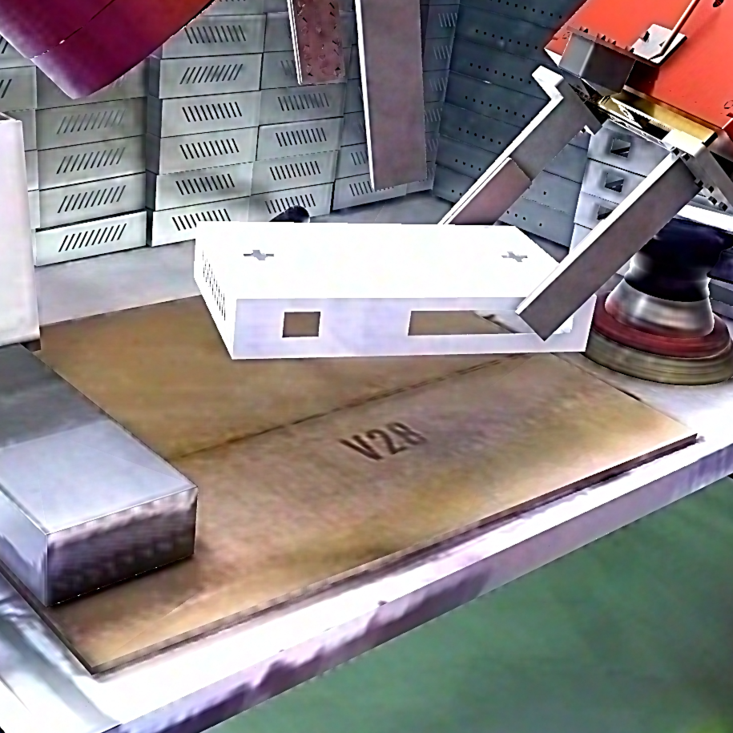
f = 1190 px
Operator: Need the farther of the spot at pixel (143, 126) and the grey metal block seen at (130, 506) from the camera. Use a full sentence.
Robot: Of the two, the spot at pixel (143, 126) and the grey metal block seen at (130, 506), the farther is the spot at pixel (143, 126).
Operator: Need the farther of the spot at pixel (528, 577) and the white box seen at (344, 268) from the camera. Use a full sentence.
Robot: Of the two, the spot at pixel (528, 577) and the white box seen at (344, 268), the farther is the spot at pixel (528, 577).
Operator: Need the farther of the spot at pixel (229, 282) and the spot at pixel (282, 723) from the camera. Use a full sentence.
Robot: Of the two, the spot at pixel (229, 282) and the spot at pixel (282, 723), the farther is the spot at pixel (282, 723).
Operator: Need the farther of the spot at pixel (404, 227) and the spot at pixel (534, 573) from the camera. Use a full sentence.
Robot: Of the two, the spot at pixel (404, 227) and the spot at pixel (534, 573), the farther is the spot at pixel (534, 573).
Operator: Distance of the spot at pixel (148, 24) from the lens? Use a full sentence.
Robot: Along the camera's viewing axis, the spot at pixel (148, 24) is 0.180 m out.
